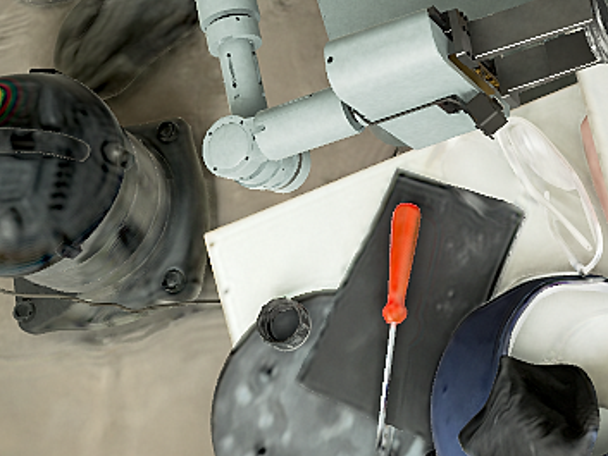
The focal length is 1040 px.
At full length, the clear safety glasses measure close to 160 mm.
The scene depth at the clear safety glasses is 982 mm.
